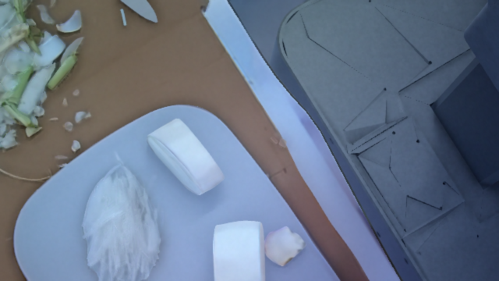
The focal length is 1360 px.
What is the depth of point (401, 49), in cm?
167.1
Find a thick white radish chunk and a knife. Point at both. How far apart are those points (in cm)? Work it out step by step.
Thick white radish chunk: pixel (198, 180), depth: about 108.9 cm
Knife: pixel (139, 7), depth: about 116.6 cm
Gap across the image: about 15.6 cm
Depth gap = 116.6 - 108.9 = 7.7 cm
Total distance = sqrt(gap across the image^2 + depth gap^2) = sqrt(15.6^2 + 7.7^2) = 17.4 cm
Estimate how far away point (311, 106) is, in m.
1.657
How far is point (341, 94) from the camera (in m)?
1.658
